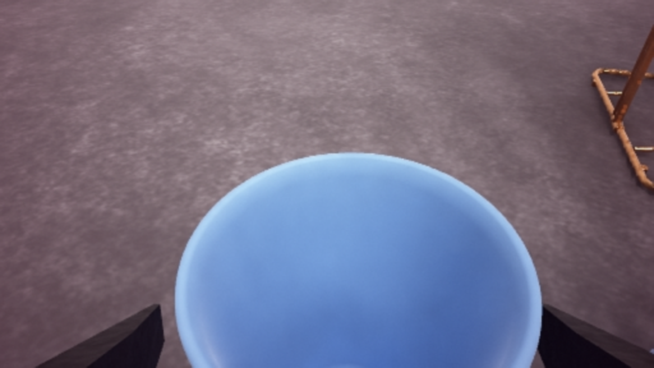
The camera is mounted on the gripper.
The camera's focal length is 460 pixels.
Is my end effector aligned on the point at (221,226) inside 2 centimetres? Return a boolean.

False

What is the separation between the fingertips and the gold wire cup rack seen at (617,127), in centimetres?

Approx. 28.8 centimetres

is the point at (65,321) more right than the gripper fingers
Return a boolean.

False

fingertips to the point at (261,335), forward component along the tool axis only, in centimetres?

Approx. 3.3 centimetres

